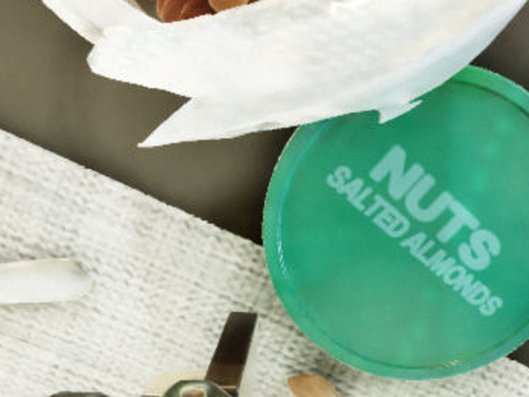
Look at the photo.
What is the two-direction offset between the gripper axis and the spot at (20, 215)? Use centimeters. Count right and down as positive. Answer: (-10.7, -3.3)
Distance of the spot at (20, 215) from the lens? Use centimeters. Answer: 16.5
